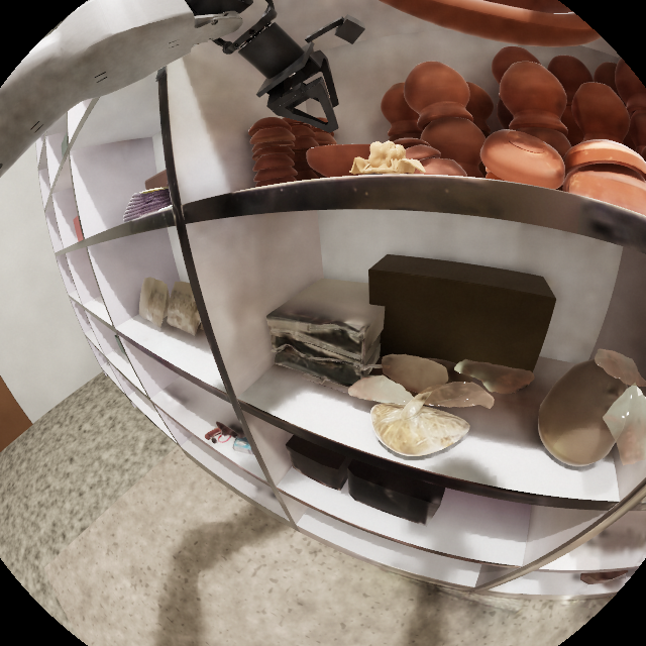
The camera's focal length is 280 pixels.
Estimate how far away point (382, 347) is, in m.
0.505
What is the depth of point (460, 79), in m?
0.202
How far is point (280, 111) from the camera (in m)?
0.242
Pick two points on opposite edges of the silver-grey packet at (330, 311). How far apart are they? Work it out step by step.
Actual size ≈ 18.5 cm
Edge pixels: (288, 300), (383, 325)
Apparent size = √((383 − 288)² + (325 − 300)²) = 98 px
